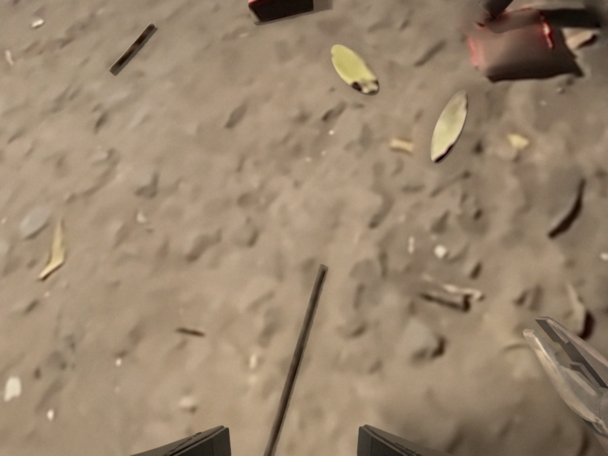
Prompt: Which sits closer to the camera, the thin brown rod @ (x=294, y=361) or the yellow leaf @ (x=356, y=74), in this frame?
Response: the thin brown rod

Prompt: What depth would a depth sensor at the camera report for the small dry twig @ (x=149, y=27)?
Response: about 11.0 inches

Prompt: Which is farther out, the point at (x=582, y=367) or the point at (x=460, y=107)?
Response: the point at (x=460, y=107)

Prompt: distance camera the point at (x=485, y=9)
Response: about 9.0 inches

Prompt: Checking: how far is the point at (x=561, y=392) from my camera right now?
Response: about 6.4 inches

